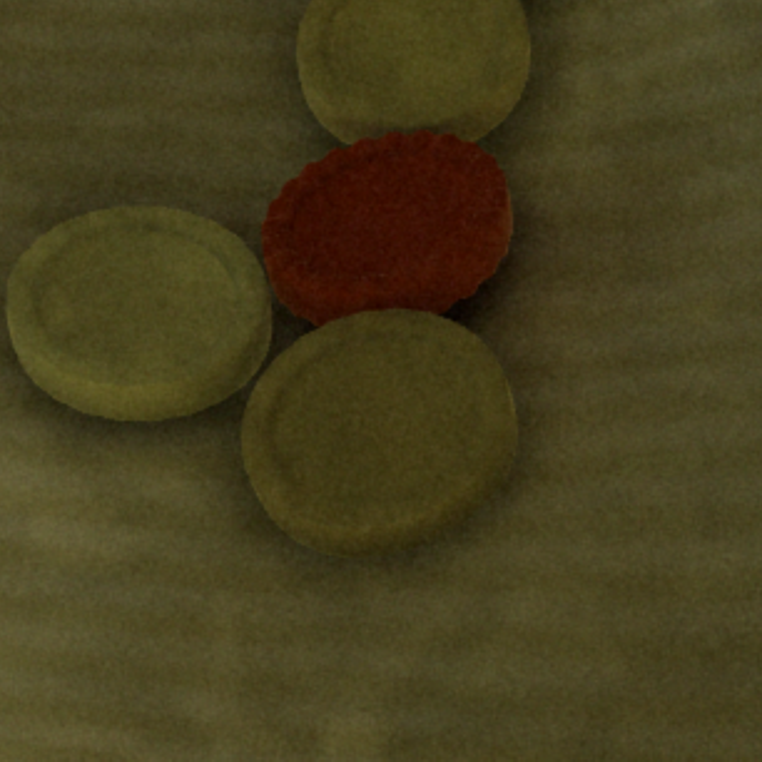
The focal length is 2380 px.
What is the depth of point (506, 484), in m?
0.274
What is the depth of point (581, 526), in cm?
26.7
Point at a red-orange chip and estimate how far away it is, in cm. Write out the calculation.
Position in the image: (439, 225)
Endpoints: (261, 238), (512, 212)
Size in the image = √((512 - 261)² + (238 - 212)²) = 252 px
Real size ≈ 3.2 cm
Distance = focal length · real size / size in the image = 2380 · 3.2 / 252 = 30.2 cm
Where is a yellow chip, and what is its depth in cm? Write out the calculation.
Position in the image: (439, 432)
Endpoints: (256, 493), (502, 370)
Size in the image = √((502 - 256)² + (493 - 370)²) = 275 px
Real size ≈ 3.2 cm
Distance = focal length · real size / size in the image = 2380 · 3.2 / 275 = 27.7 cm
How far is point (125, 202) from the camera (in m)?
0.322
